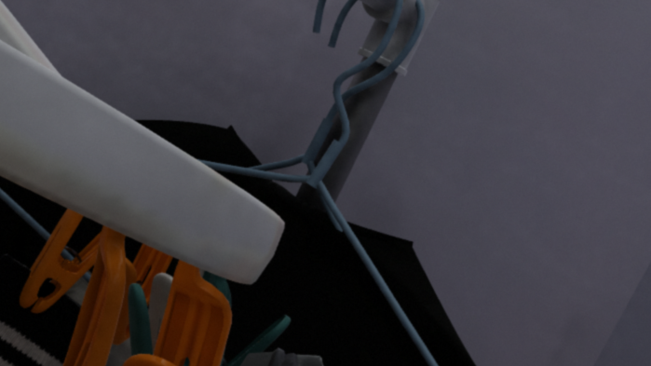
- If you stretched a string from the light blue clothes hanger at 307,155 straight to the white oval clip hanger at 47,143, how long would it be? Answer in a sentence.
- The actual distance between the light blue clothes hanger at 307,155 and the white oval clip hanger at 47,143 is close to 391 millimetres.
- If you stretched a string from pixel 267,240 straight to pixel 565,5, how long would it be? Answer in a sentence.
- The actual distance between pixel 267,240 and pixel 565,5 is close to 540 millimetres.
- If you stretched a string from pixel 494,19 straight to pixel 549,222, how long would it be? Answer in a sentence.
- The actual distance between pixel 494,19 and pixel 549,222 is close to 145 millimetres.
- If you stretched a string from pixel 412,20 straight to pixel 5,32, how long would it be? Answer in a sentence.
- The actual distance between pixel 412,20 and pixel 5,32 is close to 266 millimetres.
- From where the camera stands, is the white oval clip hanger at 47,143 or pixel 412,20 closer? Answer in a sentence.
- Comparing how far the white oval clip hanger at 47,143 and pixel 412,20 are from the camera, the nearer is the white oval clip hanger at 47,143.
- camera to the light blue clothes hanger at 307,155 distance pls
Answer in a sentence.
- From the viewpoint of this photo, the light blue clothes hanger at 307,155 is 541 millimetres away.
- What's the depth of pixel 549,222 in this frame? Tell me briefly.
- The distance from the camera to pixel 549,222 is 737 millimetres.
- please estimate depth for pixel 5,32
Tell me briefly.
- Pixel 5,32 lies at roughly 309 millimetres from the camera.
